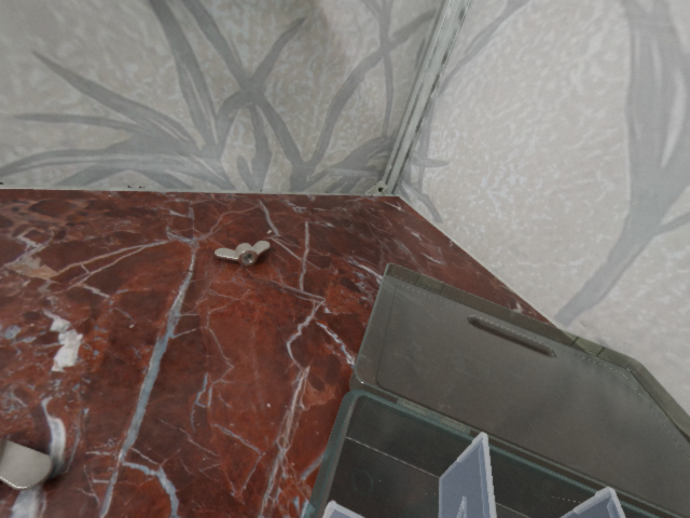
From the viewpoint, the point at column 168, row 253 is farther than the point at column 226, row 318 by approximately 0.045 metres.
By my estimate, the point at column 66, row 0 is 0.319 metres from the camera.
By my estimate, the point at column 346, row 124 is 0.544 metres from the camera.
A straight line from the point at column 253, row 213 to the point at column 66, row 0 would be 0.272 metres long.
The distance separating the point at column 226, row 318 and the point at column 536, row 241 is roughly 0.411 metres.
The point at column 346, row 124 and the point at column 101, row 295 are 0.441 metres apart.
The distance from the camera to the point at column 253, row 213 comes out to 0.405 metres.
Between the point at column 101, row 295 and the point at column 536, row 241, the nearer to the camera turns out to be the point at column 101, row 295.
